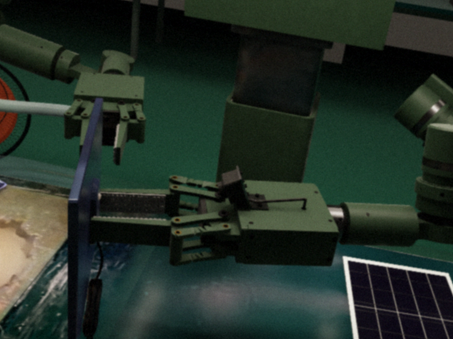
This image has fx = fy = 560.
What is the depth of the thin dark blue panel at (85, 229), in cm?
53.5
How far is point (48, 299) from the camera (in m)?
0.65
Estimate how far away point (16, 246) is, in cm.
72.5
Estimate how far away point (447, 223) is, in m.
0.57
